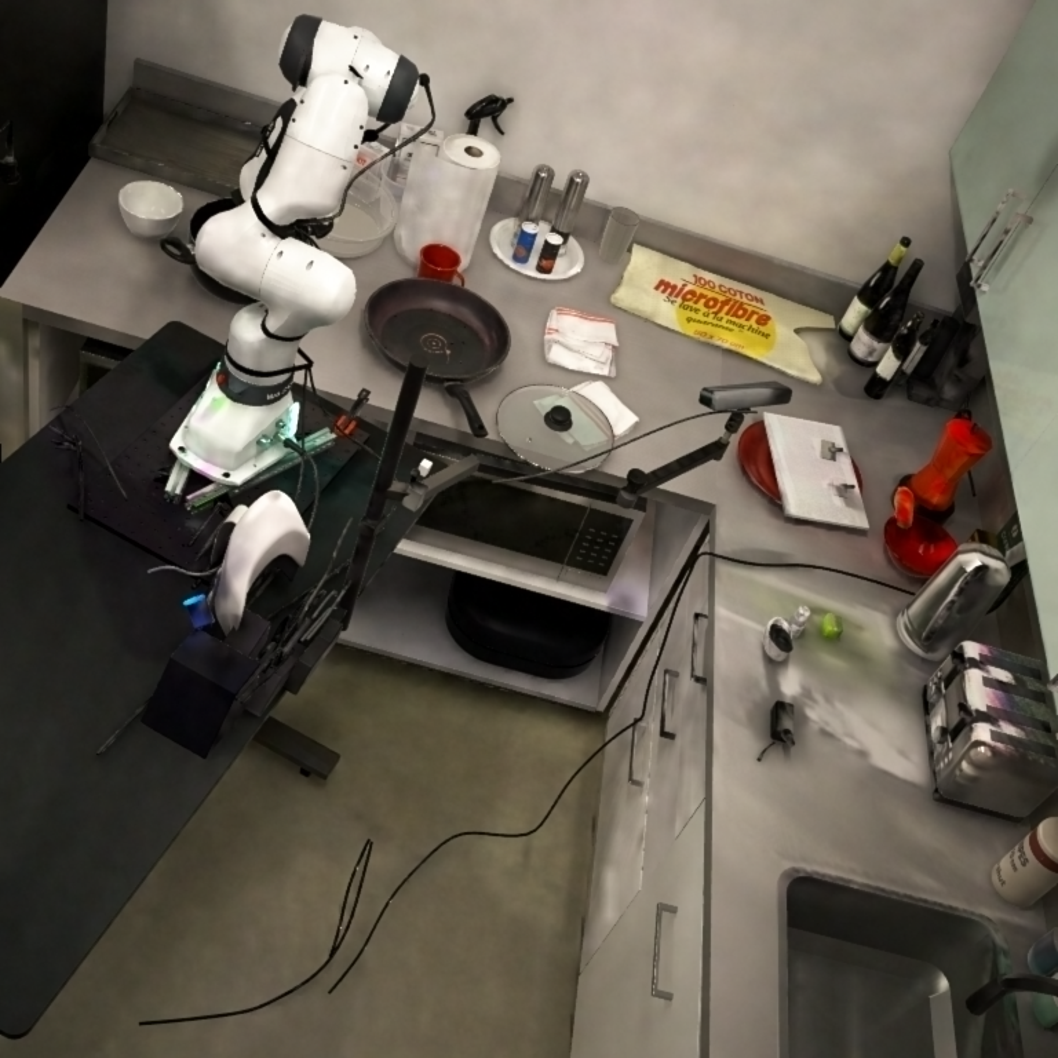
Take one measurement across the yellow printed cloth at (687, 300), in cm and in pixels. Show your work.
Physical span: about 46.5 cm
Endpoints: (621, 276), (805, 344)
Span in pixels = sqrt((805 - 621)^2 + (344 - 276)^2) = 196 px
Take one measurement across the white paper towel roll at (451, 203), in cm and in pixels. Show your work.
Physical span: about 18.4 cm
Endpoints: (403, 192), (484, 211)
Span in pixels = sqrt((484 - 403)^2 + (211 - 192)^2) = 83 px
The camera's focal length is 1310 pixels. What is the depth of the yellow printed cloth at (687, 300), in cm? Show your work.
Distance = focal length * physical span / span in pixels = 1310 * 46.5 / 196 = 310.8 cm
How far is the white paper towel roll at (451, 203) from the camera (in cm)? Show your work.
Distance = focal length * physical span / span in pixels = 1310 * 18.4 / 83 = 290.4 cm
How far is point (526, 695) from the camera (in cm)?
338.4
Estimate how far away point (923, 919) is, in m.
2.19
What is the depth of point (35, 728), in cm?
183.1
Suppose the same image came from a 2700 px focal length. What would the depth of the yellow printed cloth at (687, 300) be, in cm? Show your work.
Distance = focal length * physical span / span in pixels = 2700 * 46.5 / 196 = 640.6 cm
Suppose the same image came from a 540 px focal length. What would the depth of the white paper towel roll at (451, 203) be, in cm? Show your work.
Distance = focal length * physical span / span in pixels = 540 * 18.4 / 83 = 119.7 cm
